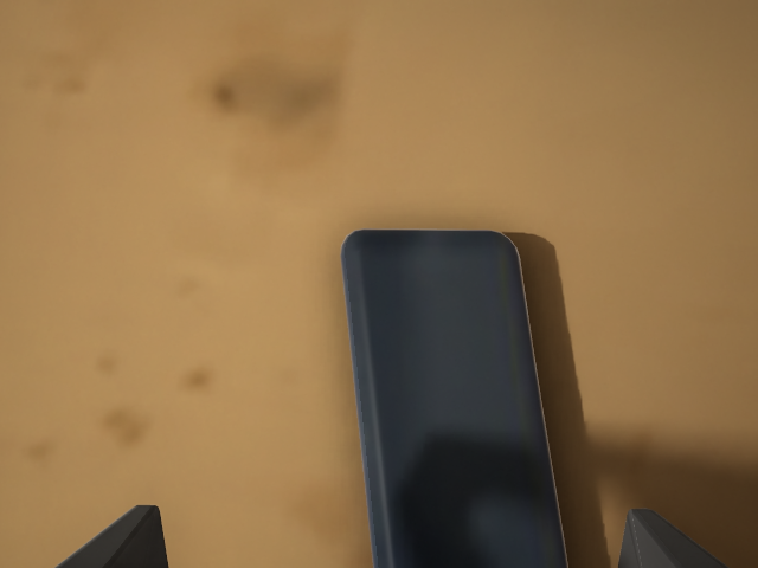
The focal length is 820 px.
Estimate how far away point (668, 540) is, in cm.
9.2
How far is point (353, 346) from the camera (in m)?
0.160
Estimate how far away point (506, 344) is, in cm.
15.8
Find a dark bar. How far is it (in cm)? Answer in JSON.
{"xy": [428, 382], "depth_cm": 15.7}
